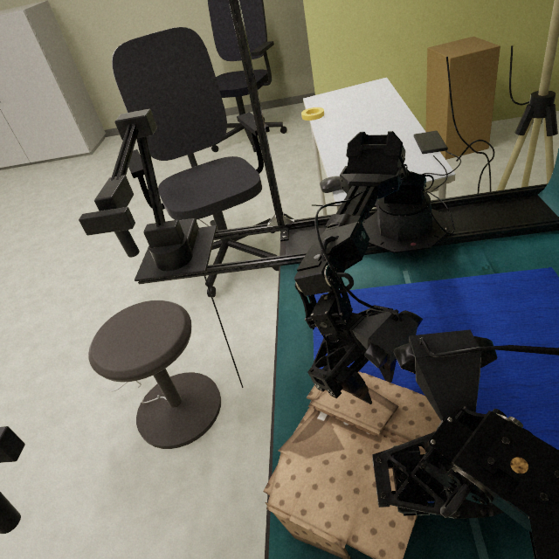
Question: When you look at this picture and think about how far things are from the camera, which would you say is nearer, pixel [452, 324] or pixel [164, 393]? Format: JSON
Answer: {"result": "pixel [452, 324]"}

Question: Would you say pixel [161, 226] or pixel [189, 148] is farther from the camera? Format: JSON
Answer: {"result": "pixel [189, 148]"}

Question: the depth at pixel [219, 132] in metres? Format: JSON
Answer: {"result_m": 2.36}

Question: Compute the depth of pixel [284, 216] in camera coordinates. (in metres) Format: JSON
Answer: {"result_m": 1.29}

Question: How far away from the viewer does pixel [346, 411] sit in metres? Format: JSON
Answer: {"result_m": 0.70}

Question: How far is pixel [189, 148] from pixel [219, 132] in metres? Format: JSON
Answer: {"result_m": 0.17}

